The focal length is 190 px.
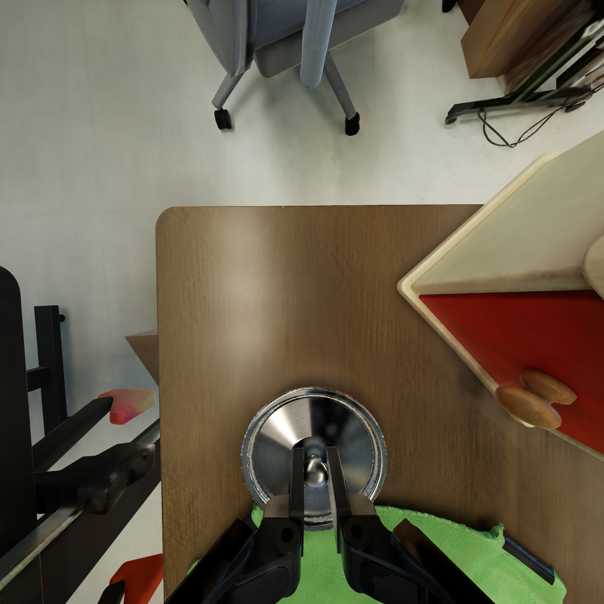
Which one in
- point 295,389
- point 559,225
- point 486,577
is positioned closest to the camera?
point 559,225

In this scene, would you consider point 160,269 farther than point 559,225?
Yes

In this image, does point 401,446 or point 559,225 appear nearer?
point 559,225

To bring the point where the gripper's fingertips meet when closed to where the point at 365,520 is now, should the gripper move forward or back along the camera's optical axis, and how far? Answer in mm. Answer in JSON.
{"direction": "back", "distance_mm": 38}

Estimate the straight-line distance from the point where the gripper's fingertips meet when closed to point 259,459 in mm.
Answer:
37

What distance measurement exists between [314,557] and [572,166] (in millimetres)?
310

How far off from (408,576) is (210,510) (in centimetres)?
15.8

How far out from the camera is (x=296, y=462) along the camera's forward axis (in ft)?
0.36

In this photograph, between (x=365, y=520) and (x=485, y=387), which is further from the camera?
(x=485, y=387)

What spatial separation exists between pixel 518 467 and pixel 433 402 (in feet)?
0.28

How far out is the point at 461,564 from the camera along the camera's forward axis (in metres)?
0.14

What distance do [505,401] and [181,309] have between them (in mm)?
208

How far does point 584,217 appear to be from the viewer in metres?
0.07

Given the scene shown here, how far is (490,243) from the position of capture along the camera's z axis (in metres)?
0.10

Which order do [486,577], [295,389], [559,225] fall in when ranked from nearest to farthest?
[559,225] < [295,389] < [486,577]

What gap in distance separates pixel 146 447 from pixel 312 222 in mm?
261

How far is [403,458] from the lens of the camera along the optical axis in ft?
0.50

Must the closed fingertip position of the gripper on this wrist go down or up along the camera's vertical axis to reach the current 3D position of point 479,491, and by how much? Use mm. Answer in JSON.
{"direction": "down", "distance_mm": 49}

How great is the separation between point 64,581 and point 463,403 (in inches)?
17.31

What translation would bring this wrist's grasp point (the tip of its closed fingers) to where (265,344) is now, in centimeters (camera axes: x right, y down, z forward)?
(-3.7, -7.0, 2.8)

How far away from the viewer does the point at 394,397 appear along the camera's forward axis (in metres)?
0.15

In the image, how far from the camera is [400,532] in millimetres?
75

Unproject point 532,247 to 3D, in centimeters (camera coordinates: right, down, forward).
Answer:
(8.8, -2.1, 7.3)

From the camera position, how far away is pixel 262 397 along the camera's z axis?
0.496 feet

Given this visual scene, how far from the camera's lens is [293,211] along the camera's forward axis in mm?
147

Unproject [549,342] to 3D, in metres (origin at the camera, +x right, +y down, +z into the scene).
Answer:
(0.098, 0.016, 0.076)

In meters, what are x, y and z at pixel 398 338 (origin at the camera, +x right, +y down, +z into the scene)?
(0.076, 0.028, 0.150)
